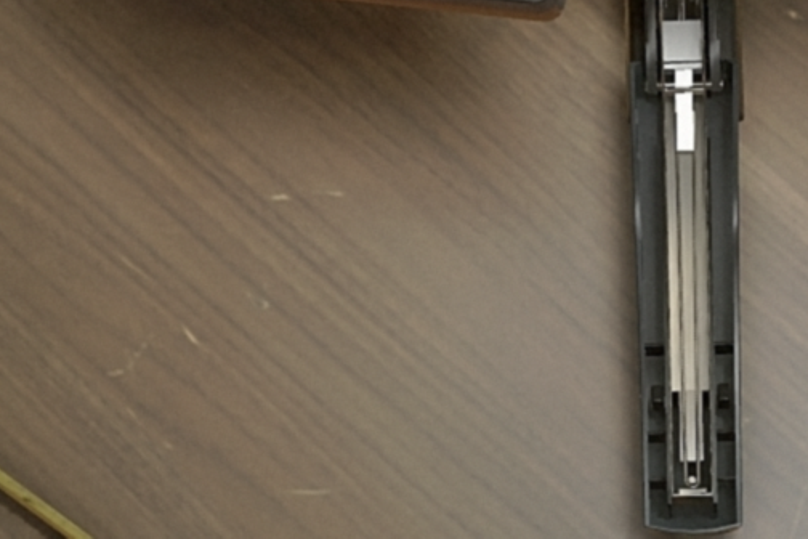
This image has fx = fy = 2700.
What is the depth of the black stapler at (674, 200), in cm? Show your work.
True size ≈ 3.3 cm
Edges: (633, 202), (738, 197)
Size in the image = √((738 - 633)² + (202 - 197)²) = 105 px
Depth = focal length · true size / size in the image = 2700 · 3.3 / 105 = 84.9 cm
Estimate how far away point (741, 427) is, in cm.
84.6
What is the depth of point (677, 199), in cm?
84.7
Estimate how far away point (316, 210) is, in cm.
87.9
